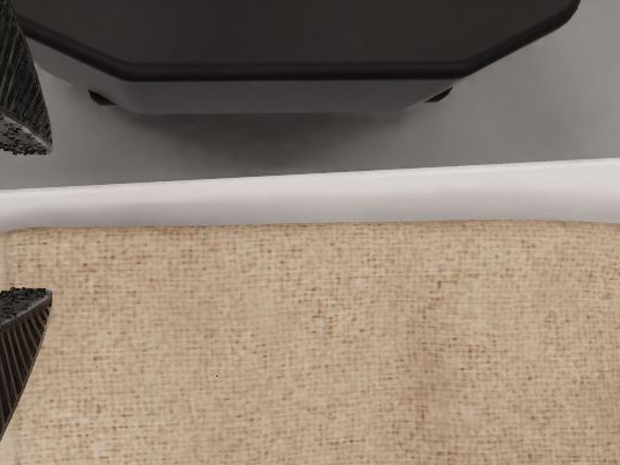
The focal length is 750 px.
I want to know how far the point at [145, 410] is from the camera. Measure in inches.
about 9.7 in
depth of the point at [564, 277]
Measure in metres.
about 0.261 m
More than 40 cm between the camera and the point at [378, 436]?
no
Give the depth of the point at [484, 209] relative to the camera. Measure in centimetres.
about 27.3 cm
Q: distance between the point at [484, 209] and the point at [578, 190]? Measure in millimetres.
about 37 mm
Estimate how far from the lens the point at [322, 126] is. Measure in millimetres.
about 1055 mm
